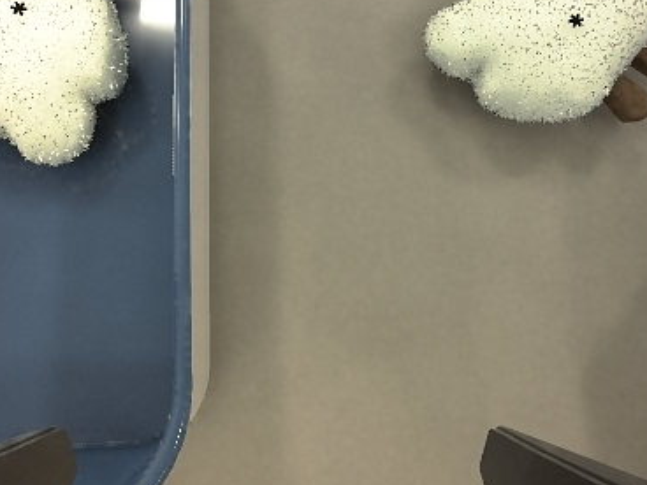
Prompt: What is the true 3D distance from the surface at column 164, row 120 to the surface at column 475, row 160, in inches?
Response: around 5.8 inches

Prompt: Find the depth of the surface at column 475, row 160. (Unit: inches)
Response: around 10.1 inches

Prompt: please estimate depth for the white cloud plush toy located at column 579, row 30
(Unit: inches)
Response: around 8.7 inches

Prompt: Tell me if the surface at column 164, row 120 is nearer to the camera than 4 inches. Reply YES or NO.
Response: NO

